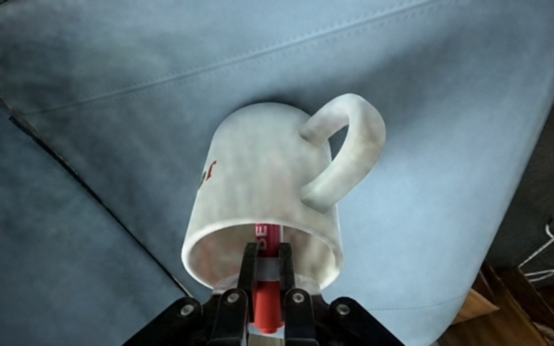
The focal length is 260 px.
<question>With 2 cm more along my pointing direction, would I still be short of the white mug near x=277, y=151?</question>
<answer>No</answer>
